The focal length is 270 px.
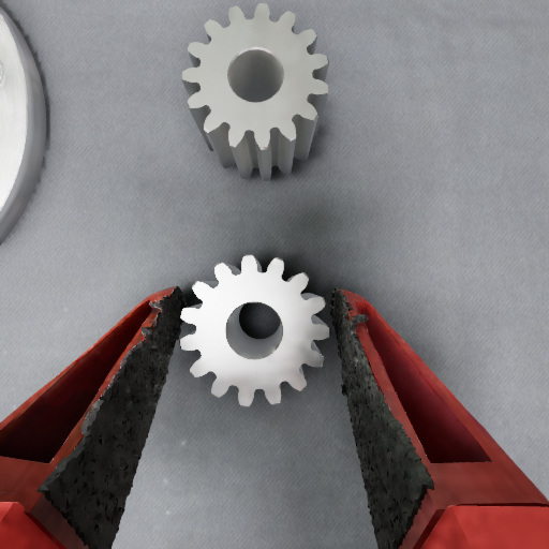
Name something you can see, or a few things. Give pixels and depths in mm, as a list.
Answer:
- silver gear (279, 75): 81 mm

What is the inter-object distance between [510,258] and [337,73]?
0.310 feet

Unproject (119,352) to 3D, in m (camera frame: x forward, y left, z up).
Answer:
(0.066, 0.038, -0.019)

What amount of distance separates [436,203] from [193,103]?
89mm

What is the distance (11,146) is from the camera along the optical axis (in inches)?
3.68

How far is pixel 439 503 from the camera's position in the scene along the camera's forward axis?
0.106 feet

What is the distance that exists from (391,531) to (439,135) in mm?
117

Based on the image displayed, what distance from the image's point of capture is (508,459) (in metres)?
0.036

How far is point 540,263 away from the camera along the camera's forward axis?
3.92 inches

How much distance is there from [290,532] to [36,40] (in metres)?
0.206

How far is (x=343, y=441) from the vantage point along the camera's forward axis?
0.098 meters

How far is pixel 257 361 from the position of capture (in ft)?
0.244

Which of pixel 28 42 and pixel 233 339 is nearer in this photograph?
pixel 233 339

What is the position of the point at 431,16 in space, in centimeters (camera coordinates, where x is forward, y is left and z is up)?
(10.2, -5.9, 9.7)

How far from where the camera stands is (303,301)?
0.074 metres

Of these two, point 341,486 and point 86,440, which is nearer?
point 86,440

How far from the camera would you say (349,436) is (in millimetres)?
99
